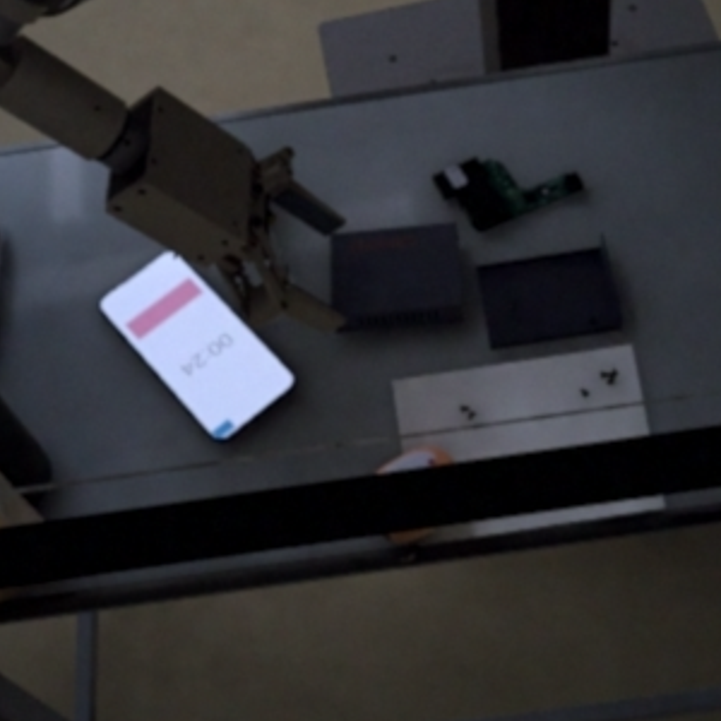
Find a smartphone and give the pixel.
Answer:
(212, 366)

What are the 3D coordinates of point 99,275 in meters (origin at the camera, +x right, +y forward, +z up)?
(-0.203, 1.007, 0.067)

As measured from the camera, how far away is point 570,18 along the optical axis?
1.294 metres

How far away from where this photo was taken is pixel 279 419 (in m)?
0.924

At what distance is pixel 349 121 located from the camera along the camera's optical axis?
3.440ft

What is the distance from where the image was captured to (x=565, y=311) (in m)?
0.933

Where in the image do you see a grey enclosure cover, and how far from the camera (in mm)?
[378,292], 934 mm

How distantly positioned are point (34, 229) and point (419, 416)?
0.360 metres

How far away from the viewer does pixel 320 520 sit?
68.6 cm

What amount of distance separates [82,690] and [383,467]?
2.235 feet

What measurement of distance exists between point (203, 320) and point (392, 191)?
182 millimetres

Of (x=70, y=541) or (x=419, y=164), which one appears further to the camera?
(x=419, y=164)

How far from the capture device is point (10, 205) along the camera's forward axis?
3.457 ft

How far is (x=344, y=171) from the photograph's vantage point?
1.024 meters

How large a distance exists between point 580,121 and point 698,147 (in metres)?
0.095

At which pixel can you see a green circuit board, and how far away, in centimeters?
(491, 200), 97.9 centimeters

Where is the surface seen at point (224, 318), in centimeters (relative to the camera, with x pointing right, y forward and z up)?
(-10.1, 96.1, 3.2)

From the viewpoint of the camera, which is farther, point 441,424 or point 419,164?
point 419,164

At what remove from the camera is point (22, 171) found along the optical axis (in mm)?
1069

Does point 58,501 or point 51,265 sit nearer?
point 58,501

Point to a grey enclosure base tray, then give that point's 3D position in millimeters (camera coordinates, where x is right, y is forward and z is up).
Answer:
(508, 287), at (109, 949, 54)
